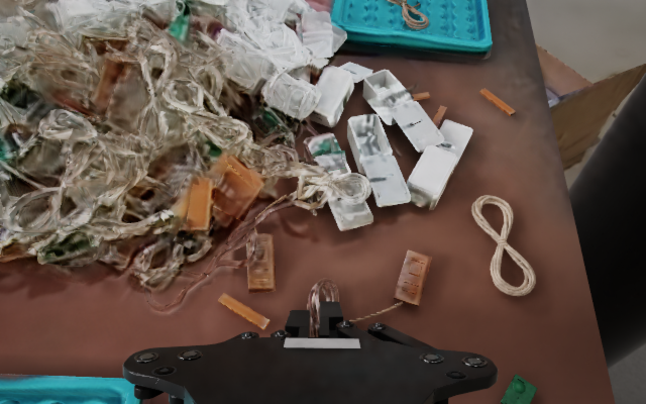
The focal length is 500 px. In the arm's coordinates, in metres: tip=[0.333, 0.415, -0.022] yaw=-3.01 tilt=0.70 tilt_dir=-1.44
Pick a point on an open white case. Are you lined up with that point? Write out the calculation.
Open white case: at (371, 154)
Spot straight below the gripper: (314, 324)
Gap right in the image: about 0.027 m
Gap up in the image: about 0.086 m
Image right, in the arm's axes = (cos(yaw), sin(yaw)) = (cos(-3.01), sin(-3.01)) = (-0.991, -0.131)
Image up, in the arm's axes = (-sin(yaw), cos(yaw)) = (0.131, -0.991)
Move = gap right * image right + gap up * image up = 0.027 * (-0.991, -0.131) + 0.086 * (0.131, -0.991) = (-0.015, -0.089) m
Target = tip + move = (0.333, 0.415) + (-0.015, -0.089) = (0.318, 0.326) m
Length of the move = sqrt((-0.015)^2 + (-0.089)^2) = 0.090 m
Lined up (within 0.02 m)? 0.090 >= 0.02, so no
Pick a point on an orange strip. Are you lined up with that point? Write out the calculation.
Orange strip: at (228, 299)
Spot straight below the gripper: (314, 324)
Gap right in the image: about -0.034 m
Gap up in the image: about 0.010 m
Image right, in the arm's axes = (cos(yaw), sin(yaw)) = (cos(-3.01), sin(-3.01)) = (-0.991, -0.131)
Image up, in the arm's axes = (-sin(yaw), cos(yaw)) = (0.131, -0.991)
Move = gap right * image right + gap up * image up = -0.034 * (-0.991, -0.131) + 0.010 * (0.131, -0.991) = (0.035, -0.005) m
Target = tip + move = (0.333, 0.415) + (0.035, -0.005) = (0.368, 0.410) m
Length of the move = sqrt(0.035^2 + (-0.005)^2) = 0.035 m
Lined up (within 0.02 m)? 0.035 >= 0.02, so no
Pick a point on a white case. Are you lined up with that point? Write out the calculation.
White case: at (444, 158)
Spot straight below the gripper: (314, 324)
Gap right in the image: about 0.058 m
Gap up in the image: about 0.074 m
Image right, in the arm's axes = (cos(yaw), sin(yaw)) = (cos(-3.01), sin(-3.01)) = (-0.991, -0.131)
Image up, in the arm's axes = (-sin(yaw), cos(yaw)) = (0.131, -0.991)
Move = gap right * image right + gap up * image up = 0.058 * (-0.991, -0.131) + 0.074 * (0.131, -0.991) = (-0.048, -0.081) m
Target = tip + move = (0.333, 0.415) + (-0.048, -0.081) = (0.285, 0.334) m
Length of the move = sqrt((-0.048)^2 + (-0.081)^2) = 0.094 m
Lined up (within 0.02 m)? 0.094 >= 0.02, so no
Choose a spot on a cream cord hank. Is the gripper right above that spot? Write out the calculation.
Cream cord hank: at (509, 288)
Spot straight below the gripper: (314, 324)
Gap right in the image: about 0.078 m
Gap up in the image: about 0.014 m
Image right, in the arm's axes = (cos(yaw), sin(yaw)) = (cos(-3.01), sin(-3.01)) = (-0.991, -0.131)
Image up, in the arm's axes = (-sin(yaw), cos(yaw)) = (0.131, -0.991)
Move = gap right * image right + gap up * image up = 0.078 * (-0.991, -0.131) + 0.014 * (0.131, -0.991) = (-0.075, -0.024) m
Target = tip + move = (0.333, 0.415) + (-0.075, -0.024) = (0.258, 0.391) m
Length of the move = sqrt((-0.075)^2 + (-0.024)^2) = 0.079 m
Lined up (within 0.02 m)? 0.079 >= 0.02, so no
